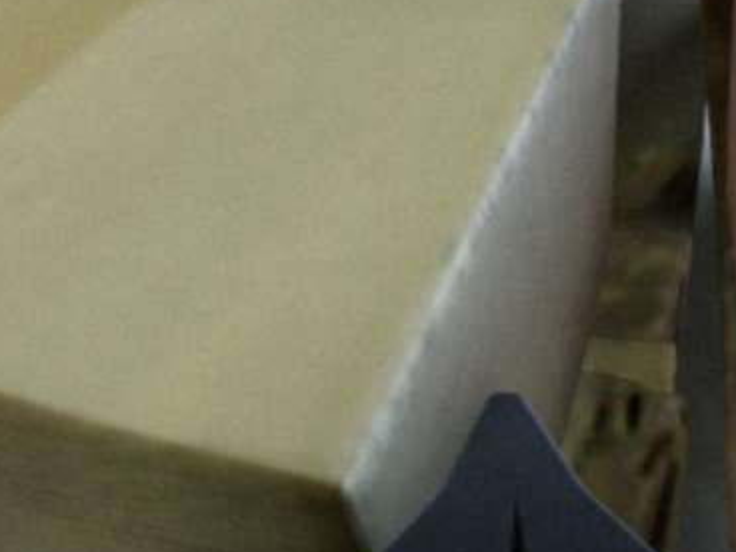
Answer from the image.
<question>I want to know how far the spot at (415, 285) is from the camera. (Unit: cm)</question>
<answer>about 8.8 centimeters</answer>
<question>Which is at less depth: the spot at (493, 303) or the spot at (625, 295)?</question>
<answer>the spot at (493, 303)</answer>
<question>How far is it from the spot at (625, 295) over to the spot at (413, 435), in cm?</question>
<answer>about 17.0 centimeters</answer>
<question>Say how far the spot at (493, 303) is from the spot at (321, 311). (Unit: cm)</question>
<answer>about 3.0 centimeters</answer>
<question>How far would I have to move to get from the spot at (415, 285) to the spot at (13, 249) in a straight line, in cm?</question>
<answer>about 5.2 centimeters</answer>
<question>Tell me the distance from the camera to the spot at (247, 207). (Unit: cm)</question>
<answer>about 10.4 centimeters</answer>
